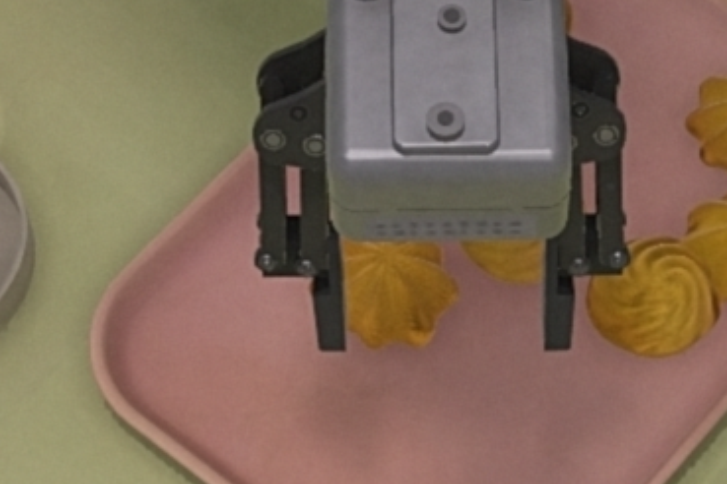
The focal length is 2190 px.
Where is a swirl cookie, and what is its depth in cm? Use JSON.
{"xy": [660, 280], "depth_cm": 66.3}
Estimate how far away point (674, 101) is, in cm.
70.6
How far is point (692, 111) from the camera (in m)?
0.704
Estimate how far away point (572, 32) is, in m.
0.715
